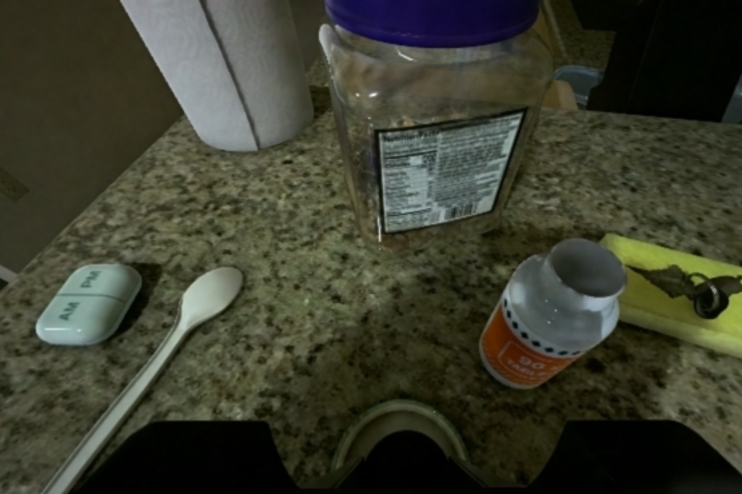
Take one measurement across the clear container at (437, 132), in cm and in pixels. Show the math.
True size ≈ 13.5 cm
Edge pixels: (423, 248), (436, 48)
Apparent size = √((436 − 423)² + (248 − 48)²) = 200 px
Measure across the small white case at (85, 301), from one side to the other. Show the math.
True size ≈ 4.8 cm
Edge pixels: (63, 285), (118, 327)
Apparent size = √((118 − 63)² + (327 − 285)²) = 69 px
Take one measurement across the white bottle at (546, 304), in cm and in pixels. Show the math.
True size ≈ 4.9 cm
Edge pixels: (519, 266), (582, 354)
Apparent size = √((582 − 519)² + (354 − 266)²) = 108 px
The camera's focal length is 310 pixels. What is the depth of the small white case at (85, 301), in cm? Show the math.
Depth = focal length × true size / apparent size = 310 × 4.8 / 69 = 21.6 cm
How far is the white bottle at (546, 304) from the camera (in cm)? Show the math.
Depth = focal length × true size / apparent size = 310 × 4.9 / 108 = 14.1 cm
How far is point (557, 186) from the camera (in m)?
0.315
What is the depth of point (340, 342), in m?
0.218
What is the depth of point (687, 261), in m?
0.240
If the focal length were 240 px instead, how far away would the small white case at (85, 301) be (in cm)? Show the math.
Depth = focal length × true size / apparent size = 240 × 4.8 / 69 = 16.7 cm
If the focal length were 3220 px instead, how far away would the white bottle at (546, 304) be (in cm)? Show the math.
Depth = focal length × true size / apparent size = 3220 × 4.9 / 108 = 146.1 cm
